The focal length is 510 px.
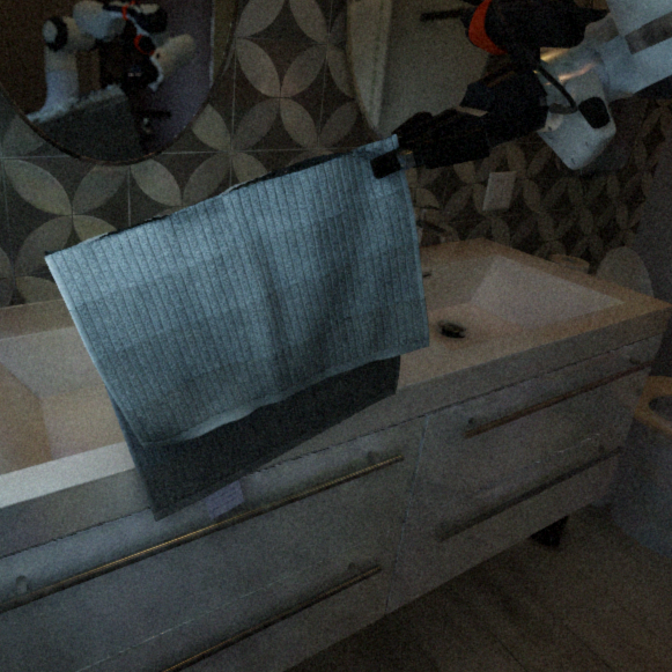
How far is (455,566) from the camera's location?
125.8 cm

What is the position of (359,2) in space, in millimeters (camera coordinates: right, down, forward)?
(49, -718, 1031)

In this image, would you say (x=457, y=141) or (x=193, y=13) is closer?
(x=457, y=141)

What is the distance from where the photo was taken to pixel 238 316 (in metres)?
0.55

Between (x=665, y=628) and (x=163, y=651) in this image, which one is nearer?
(x=163, y=651)

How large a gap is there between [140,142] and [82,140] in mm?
110

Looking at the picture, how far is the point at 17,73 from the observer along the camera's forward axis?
28.04 inches

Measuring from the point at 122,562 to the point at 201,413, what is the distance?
217 millimetres

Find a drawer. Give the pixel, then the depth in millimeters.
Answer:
(308, 522), 879 millimeters

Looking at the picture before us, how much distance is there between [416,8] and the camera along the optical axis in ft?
3.71

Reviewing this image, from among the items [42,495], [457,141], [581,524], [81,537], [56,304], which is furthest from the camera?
[581,524]

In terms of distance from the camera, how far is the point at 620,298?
52.31 inches

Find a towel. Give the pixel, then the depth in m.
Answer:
(281, 359), 0.589 m

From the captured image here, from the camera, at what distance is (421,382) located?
88.8cm

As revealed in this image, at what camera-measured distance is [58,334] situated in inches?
33.68

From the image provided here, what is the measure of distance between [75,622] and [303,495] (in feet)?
1.10

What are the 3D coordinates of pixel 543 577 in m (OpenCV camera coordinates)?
(0.557, 0.666, 1.782)

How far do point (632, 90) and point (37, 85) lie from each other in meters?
0.83

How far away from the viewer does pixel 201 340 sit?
1.809 feet
